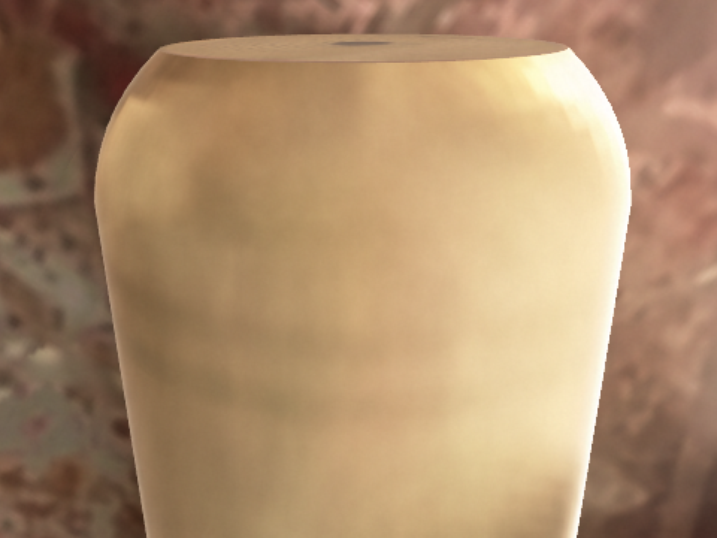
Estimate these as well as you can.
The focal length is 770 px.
10 centimeters — is point (248, 223) closer than that to the camera? Return a boolean.
True

From where this photo was taken, how far away is point (99, 75)? Report lengths in cm.
Around 12.6 centimeters.

What's the camera depth reading for point (539, 36)? Report lengths in cm.
Around 12.3 centimeters.

